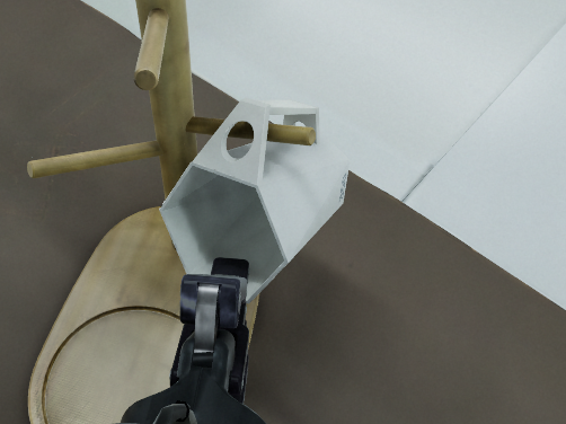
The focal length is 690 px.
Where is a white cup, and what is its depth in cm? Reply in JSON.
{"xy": [253, 210], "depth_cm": 46.0}
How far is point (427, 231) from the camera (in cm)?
54.5
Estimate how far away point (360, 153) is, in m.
0.593
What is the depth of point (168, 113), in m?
0.390
